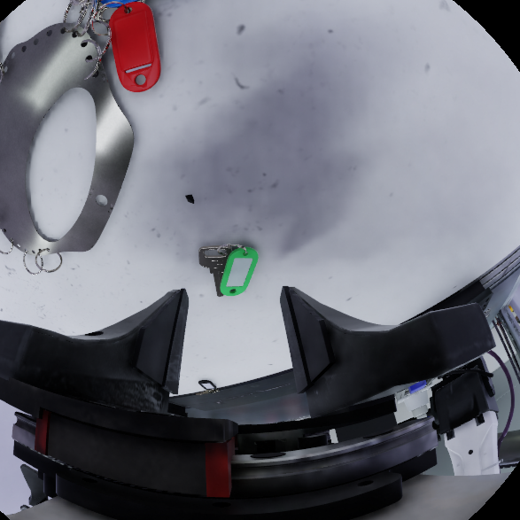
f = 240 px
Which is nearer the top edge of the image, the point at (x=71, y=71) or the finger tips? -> The point at (x=71, y=71) is nearer the top of the image than the finger tips.
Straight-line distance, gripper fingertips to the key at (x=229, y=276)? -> Around 2.7cm, I'd say.
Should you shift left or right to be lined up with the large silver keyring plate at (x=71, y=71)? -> Should be left.
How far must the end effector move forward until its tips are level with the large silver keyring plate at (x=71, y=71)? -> Around 3.7cm to go.
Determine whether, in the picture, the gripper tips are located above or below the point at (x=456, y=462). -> In the picture, the gripper tips are above the point at (x=456, y=462).
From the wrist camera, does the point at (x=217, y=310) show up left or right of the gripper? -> I'd say left.
